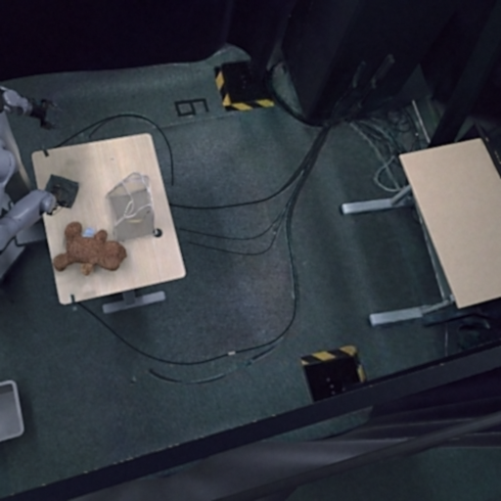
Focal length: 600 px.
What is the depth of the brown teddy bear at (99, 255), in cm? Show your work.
Physical size ≈ 26.8 cm
Edges: (65, 245), (121, 263)
Size in the image = √((121 − 65)² + (263 − 245)²) = 59 px
Depth = focal length × physical size / size in the image = 600 × 26.8 / 59 = 272.5 cm
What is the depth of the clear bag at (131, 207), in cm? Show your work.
Physical size ≈ 29.9 cm
Edges: (126, 177), (137, 238)
Size in the image = √((137 − 126)² + (238 − 177)²) = 62 px
Depth = focal length × physical size / size in the image = 600 × 29.9 / 62 = 289.4 cm
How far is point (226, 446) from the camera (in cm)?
118.6
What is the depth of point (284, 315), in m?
3.55
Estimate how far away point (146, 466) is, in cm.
115.2
